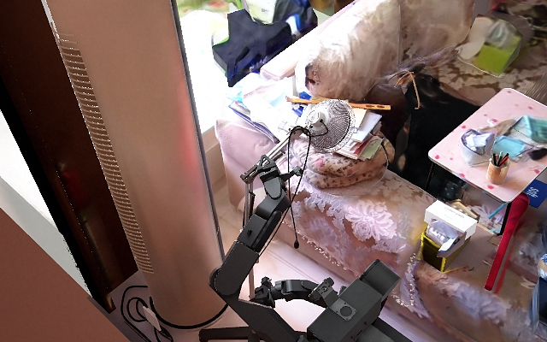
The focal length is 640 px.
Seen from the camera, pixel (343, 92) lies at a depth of 2.89 metres.
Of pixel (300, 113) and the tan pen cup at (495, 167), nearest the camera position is the tan pen cup at (495, 167).
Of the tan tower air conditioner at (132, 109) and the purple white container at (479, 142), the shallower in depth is the tan tower air conditioner.
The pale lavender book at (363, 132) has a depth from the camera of 2.70 metres.
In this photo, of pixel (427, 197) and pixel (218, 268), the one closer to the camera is pixel (218, 268).
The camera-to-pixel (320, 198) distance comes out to 2.72 metres.
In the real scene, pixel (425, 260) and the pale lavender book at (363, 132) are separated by 0.58 metres, point to point.
